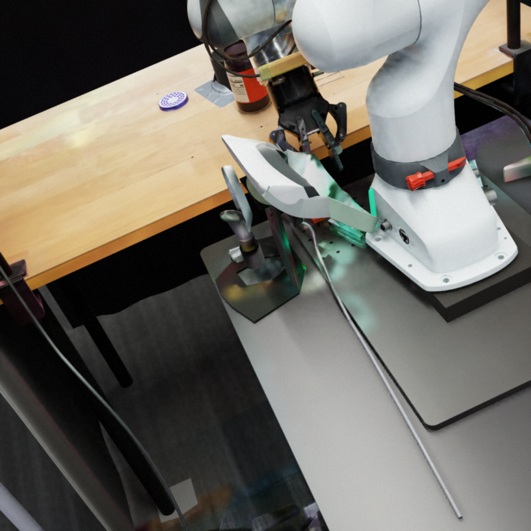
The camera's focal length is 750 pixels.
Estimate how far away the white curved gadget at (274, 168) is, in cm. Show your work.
Actual span ≈ 22.7 cm
Endpoints: (226, 134), (359, 230)
Span in pixels = √((359 - 226)² + (230 - 134)²) = 164 px
Distance from the camera = focal length × actual span / span in pixels = 750 × 22.7 / 164 = 103.8 cm
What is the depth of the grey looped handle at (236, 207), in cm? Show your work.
Actual span ≈ 4.8 cm
Endpoints: (219, 215), (248, 203)
Span in pixels = √((248 - 219)² + (215 - 203)²) = 31 px
Distance from the camera = focal length × actual span / span in pixels = 750 × 4.8 / 31 = 116.1 cm
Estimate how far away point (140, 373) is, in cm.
224.6
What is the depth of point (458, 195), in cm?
96.8
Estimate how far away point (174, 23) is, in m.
1.966
